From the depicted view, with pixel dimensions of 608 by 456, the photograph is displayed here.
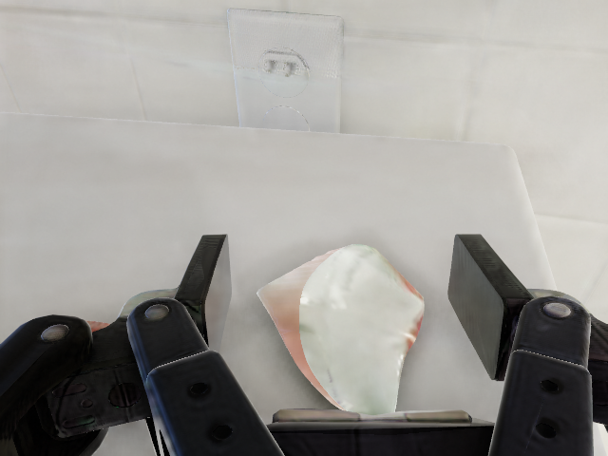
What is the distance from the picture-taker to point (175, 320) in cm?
9.5

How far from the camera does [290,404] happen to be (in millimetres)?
138

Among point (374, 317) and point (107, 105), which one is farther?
point (107, 105)

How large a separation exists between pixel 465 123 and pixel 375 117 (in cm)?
5.5

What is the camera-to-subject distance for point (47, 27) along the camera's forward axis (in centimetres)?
33.5

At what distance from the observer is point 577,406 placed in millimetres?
70

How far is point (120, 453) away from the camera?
0.129 meters

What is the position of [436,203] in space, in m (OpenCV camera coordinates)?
(0.054, -0.010, 0.203)

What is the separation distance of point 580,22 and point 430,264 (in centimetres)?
16.9

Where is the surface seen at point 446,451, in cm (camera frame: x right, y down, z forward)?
(2.0, 3.2, 7.1)

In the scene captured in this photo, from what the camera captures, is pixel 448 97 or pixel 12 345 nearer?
pixel 12 345

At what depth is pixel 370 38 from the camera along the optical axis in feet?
0.934

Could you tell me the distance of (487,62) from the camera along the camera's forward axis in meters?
0.277

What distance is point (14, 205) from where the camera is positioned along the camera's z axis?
20.7 cm

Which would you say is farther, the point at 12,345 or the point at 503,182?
the point at 503,182

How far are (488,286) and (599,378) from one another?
0.094 ft

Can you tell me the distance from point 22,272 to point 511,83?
0.260 m
